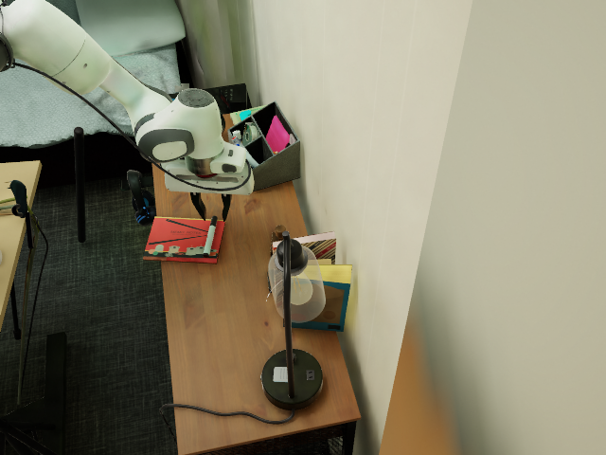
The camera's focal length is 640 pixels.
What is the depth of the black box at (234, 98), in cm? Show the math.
Actual size ≈ 9.6 cm
Endpoints: (222, 100), (247, 97)
Apparent size = sqrt((247 - 222)^2 + (100 - 97)^2) = 25 px
Distance from the camera = focal length * actual size / apparent size = 640 * 9.6 / 25 = 245.8 cm
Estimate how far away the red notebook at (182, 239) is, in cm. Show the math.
Actual size ≈ 18.0 cm
Endpoints: (148, 238), (221, 242)
Apparent size = sqrt((221 - 148)^2 + (242 - 238)^2) = 73 px
Distance from the camera = focal length * actual size / apparent size = 640 * 18.0 / 73 = 157.8 cm
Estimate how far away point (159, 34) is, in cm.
258.8
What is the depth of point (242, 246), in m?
1.558
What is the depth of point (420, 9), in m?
0.685
